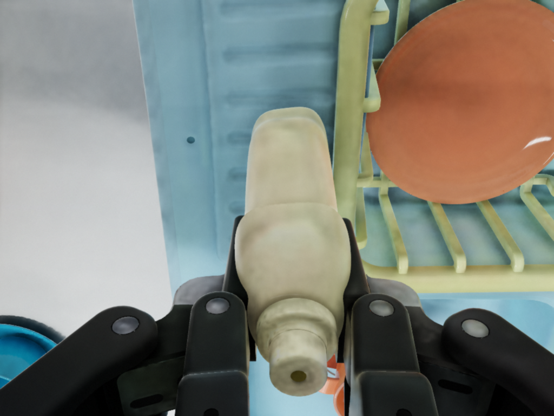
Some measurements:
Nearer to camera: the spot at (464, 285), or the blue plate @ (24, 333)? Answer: The spot at (464, 285) and the blue plate @ (24, 333) differ in depth, and the closer of them is the spot at (464, 285).
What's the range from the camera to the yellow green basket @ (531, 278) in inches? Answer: Measured from the camera, the yellow green basket @ (531, 278) is 8.7 inches away.
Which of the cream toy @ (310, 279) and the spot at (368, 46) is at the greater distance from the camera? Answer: When the cream toy @ (310, 279) and the spot at (368, 46) are compared by camera distance, the farther is the spot at (368, 46).
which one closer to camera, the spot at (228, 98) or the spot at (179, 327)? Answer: For the spot at (228, 98) versus the spot at (179, 327), closer to the camera is the spot at (179, 327).
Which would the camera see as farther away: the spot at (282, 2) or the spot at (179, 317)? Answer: As for the spot at (282, 2) and the spot at (179, 317), the farther away is the spot at (282, 2).
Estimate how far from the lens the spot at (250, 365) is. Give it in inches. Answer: As far as I can tell, the spot at (250, 365) is 13.4 inches from the camera.
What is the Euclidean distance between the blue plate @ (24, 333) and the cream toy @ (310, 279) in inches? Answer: As the crow flies, the blue plate @ (24, 333) to the cream toy @ (310, 279) is 13.4 inches.
